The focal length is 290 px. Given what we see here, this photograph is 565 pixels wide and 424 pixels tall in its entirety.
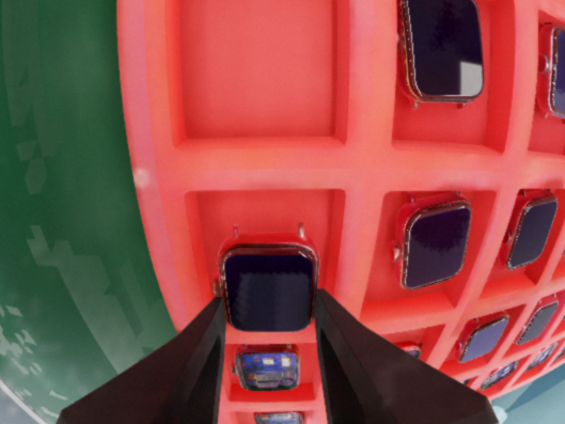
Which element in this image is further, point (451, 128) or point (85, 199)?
point (85, 199)

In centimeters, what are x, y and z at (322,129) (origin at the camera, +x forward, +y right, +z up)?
(10.2, 1.4, 3.0)

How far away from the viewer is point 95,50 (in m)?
0.095

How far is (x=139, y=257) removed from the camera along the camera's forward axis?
142 millimetres

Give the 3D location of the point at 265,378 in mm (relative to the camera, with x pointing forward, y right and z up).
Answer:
(154, -9, -99)

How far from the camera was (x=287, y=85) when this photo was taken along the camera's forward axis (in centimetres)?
9.5

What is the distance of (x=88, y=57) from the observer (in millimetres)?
96

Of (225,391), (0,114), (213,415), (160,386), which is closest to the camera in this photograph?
(160,386)

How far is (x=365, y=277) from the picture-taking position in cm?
11.5

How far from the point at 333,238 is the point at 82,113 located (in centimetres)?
12.6

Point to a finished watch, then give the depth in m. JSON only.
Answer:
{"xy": [251, 292], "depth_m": 0.102}

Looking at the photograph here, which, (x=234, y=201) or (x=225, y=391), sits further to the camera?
(x=225, y=391)

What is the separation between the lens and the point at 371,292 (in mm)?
138

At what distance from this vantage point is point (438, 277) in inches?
4.77

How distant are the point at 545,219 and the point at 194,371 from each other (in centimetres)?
17.2

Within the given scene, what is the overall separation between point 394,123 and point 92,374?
30.2 centimetres

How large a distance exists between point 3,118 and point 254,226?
152 mm

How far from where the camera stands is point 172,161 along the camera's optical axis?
9.0 centimetres
